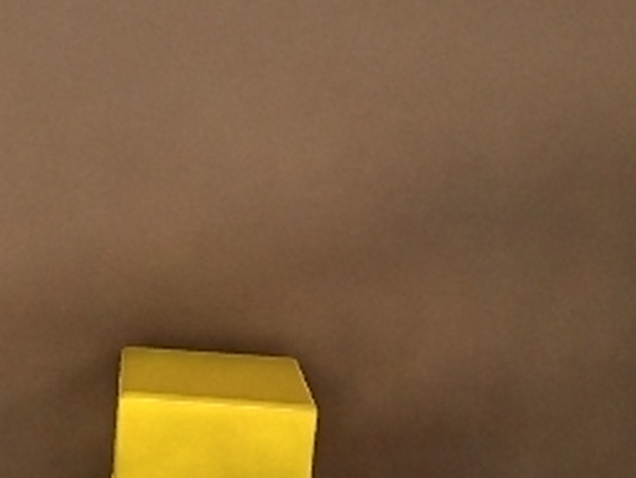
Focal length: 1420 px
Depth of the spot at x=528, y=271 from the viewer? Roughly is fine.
16 inches
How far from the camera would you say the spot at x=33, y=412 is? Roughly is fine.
15 inches
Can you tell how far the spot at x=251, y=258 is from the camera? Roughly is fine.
15 inches
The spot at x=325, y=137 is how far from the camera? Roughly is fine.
15 inches
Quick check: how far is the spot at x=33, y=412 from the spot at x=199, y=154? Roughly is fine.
3 inches
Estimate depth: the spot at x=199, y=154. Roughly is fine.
15 inches
